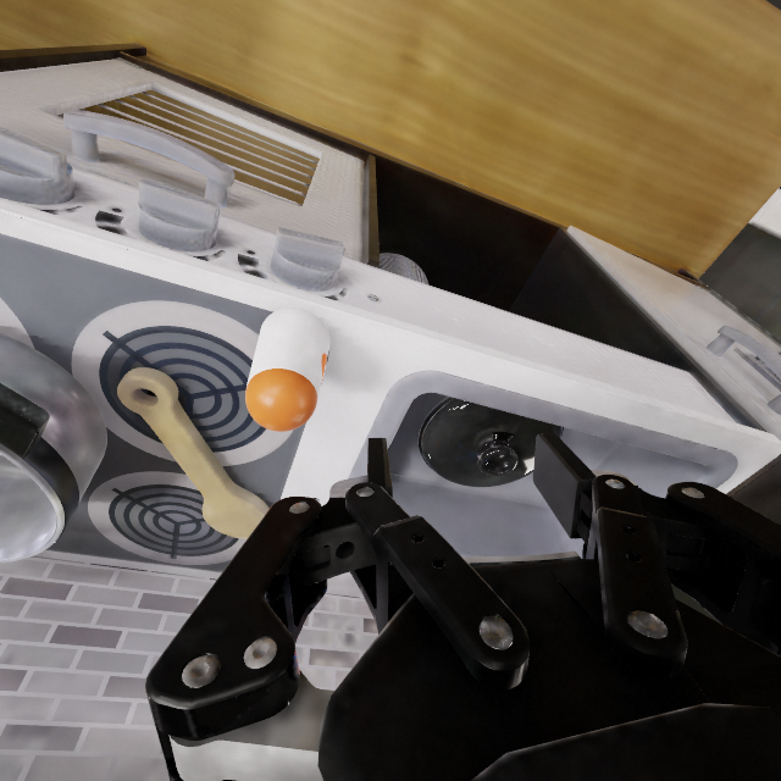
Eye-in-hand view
**Distance of the wooden spoon at pixel [225, 503] from the gripper fingertips? In cm, please.**
~18 centimeters.

**Operator check: the surface at [173, 215] left or right of TCP?**
Left.

**how much do we translate the arm in the plane perpendicular to the gripper's axis to target the surface at [204, 508]
In cm, please.**
15 centimeters left and 8 centimeters down.

**The hob knob at pixel [190, 215] is on the left or the right of the end effector?**
Left.

**how far in front of the tool tip is the hob knob at pixel [190, 215], along the approach
In cm, please.**
~9 centimeters.

**Which side would I find the surface at [6, 513] on relative to my fingers, left or right?**
Left.

**How much up or down, in gripper terms, separates the jaws' aim from the hob knob at pixel [190, 215]? In cm, please.**
10 centimeters up.

